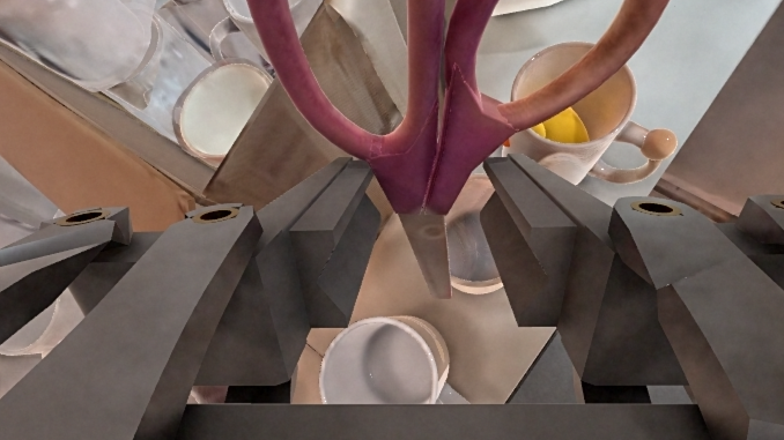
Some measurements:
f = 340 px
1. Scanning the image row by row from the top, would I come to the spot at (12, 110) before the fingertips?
Yes.
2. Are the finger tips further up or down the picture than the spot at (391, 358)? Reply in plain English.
In the picture, the finger tips appear further up.
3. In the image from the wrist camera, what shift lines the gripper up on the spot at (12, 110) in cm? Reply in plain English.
Move 24.2 centimetres left and 1.6 centimetres up to align with the spot at (12, 110).
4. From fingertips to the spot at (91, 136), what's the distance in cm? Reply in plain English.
I estimate 16.8 centimetres.
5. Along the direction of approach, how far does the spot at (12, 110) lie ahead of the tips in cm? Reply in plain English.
Close to 10.0 centimetres.
